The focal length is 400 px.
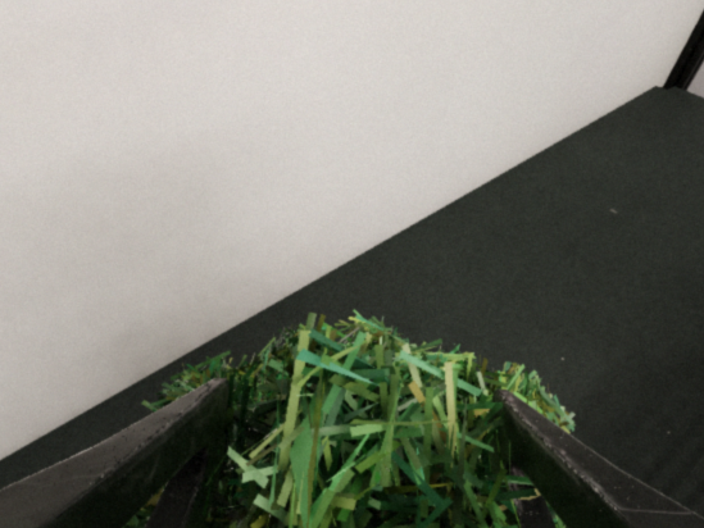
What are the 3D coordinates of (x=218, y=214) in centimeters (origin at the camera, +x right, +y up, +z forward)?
(-11.3, 4.2, 34.6)

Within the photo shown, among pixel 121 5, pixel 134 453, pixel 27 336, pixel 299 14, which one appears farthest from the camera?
pixel 27 336

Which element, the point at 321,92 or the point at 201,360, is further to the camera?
the point at 201,360

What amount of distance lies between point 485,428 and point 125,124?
0.927 ft

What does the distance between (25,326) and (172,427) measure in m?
0.333

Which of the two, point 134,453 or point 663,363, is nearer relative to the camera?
point 134,453

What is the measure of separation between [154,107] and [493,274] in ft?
1.184

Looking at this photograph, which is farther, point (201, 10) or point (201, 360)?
point (201, 360)

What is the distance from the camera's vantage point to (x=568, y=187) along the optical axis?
1.703ft

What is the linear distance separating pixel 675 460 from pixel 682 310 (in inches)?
6.24

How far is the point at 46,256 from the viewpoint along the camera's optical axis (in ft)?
0.956

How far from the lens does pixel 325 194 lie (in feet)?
1.309

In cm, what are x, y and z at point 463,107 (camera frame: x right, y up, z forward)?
(12.3, 17.2, 42.9)

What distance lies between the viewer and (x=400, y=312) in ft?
1.410

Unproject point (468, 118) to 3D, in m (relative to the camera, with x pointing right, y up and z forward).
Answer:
(0.134, 0.166, 0.446)

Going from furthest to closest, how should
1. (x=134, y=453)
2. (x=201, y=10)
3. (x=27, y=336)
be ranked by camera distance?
(x=27, y=336), (x=201, y=10), (x=134, y=453)

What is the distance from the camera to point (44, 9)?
21.1cm

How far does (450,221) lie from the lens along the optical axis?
0.505m

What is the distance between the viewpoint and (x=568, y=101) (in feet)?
1.774

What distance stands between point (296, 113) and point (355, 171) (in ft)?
0.313

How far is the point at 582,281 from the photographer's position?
0.427 meters

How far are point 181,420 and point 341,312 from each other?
1.215ft

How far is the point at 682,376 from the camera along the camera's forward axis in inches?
13.83
